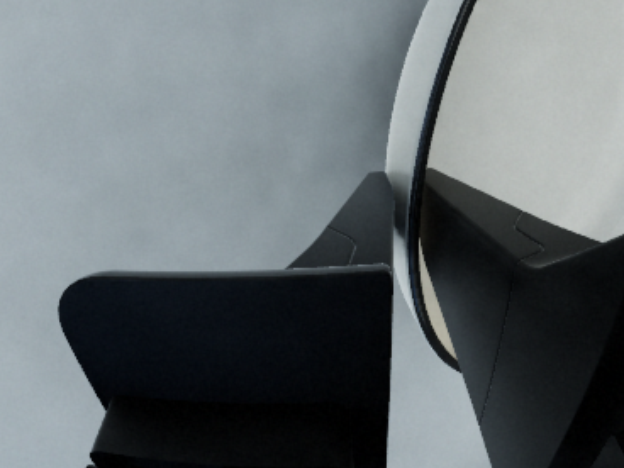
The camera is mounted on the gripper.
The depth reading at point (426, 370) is 23.7 cm.
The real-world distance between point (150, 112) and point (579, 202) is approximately 16.2 cm.
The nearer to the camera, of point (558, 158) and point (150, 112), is point (150, 112).
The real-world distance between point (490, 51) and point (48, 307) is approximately 15.2 cm.
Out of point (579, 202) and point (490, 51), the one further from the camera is point (579, 202).
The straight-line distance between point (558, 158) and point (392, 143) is 8.9 cm.
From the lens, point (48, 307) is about 13.2 cm away.
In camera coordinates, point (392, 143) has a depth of 9.9 cm.
